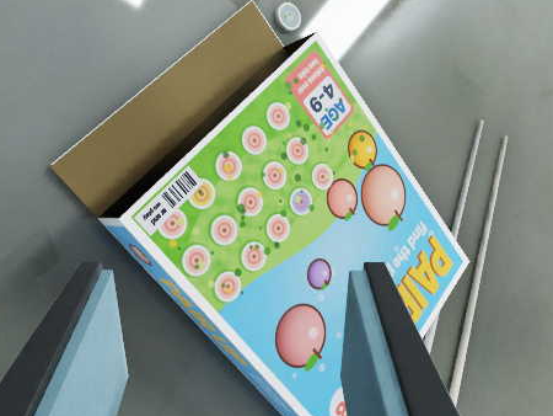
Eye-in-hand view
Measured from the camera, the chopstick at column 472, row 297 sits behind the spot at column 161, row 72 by 13.0 centimetres.
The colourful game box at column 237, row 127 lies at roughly 26.0 centimetres from the camera.
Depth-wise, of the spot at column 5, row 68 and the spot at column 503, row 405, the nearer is the spot at column 5, row 68.
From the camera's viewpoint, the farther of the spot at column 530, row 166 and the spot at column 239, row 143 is the spot at column 530, row 166.
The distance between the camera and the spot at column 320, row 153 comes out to 28.8 centimetres.
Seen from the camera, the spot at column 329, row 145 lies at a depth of 29.2 centimetres.
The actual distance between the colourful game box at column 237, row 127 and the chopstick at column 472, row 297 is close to 24.6 centimetres.
